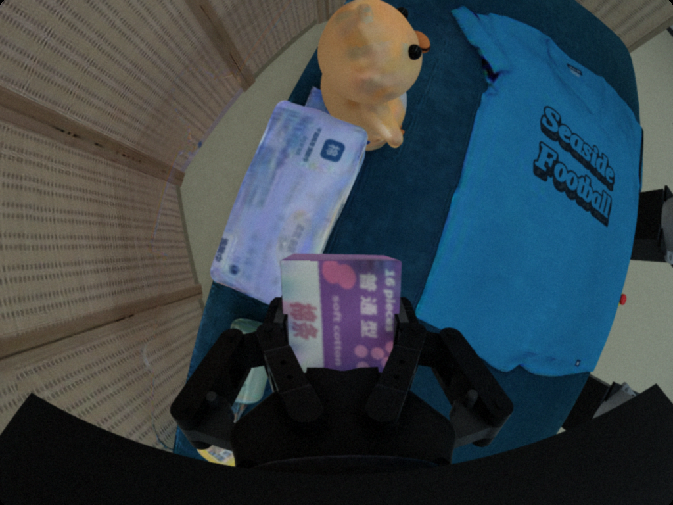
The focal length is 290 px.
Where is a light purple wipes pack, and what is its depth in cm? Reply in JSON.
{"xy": [292, 192], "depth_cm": 26.6}
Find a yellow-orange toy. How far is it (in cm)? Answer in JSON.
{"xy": [380, 62], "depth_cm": 18.1}
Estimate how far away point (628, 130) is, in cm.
35.6
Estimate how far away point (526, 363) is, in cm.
37.4
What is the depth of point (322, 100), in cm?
30.1
